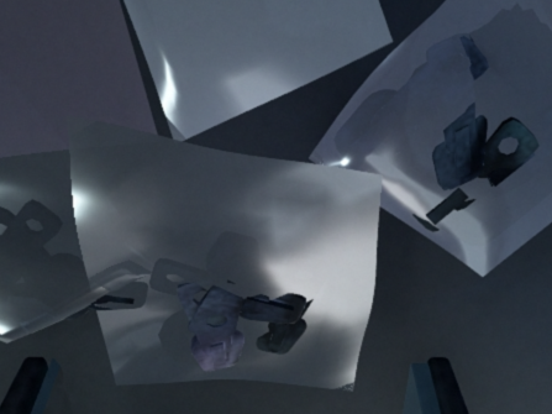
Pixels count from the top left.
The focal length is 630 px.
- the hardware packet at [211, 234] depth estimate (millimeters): 104
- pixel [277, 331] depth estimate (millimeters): 123
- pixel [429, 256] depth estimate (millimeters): 122
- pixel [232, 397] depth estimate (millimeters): 141
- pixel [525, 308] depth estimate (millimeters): 129
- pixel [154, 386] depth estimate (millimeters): 139
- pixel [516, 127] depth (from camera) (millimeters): 103
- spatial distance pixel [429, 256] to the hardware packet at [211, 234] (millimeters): 44
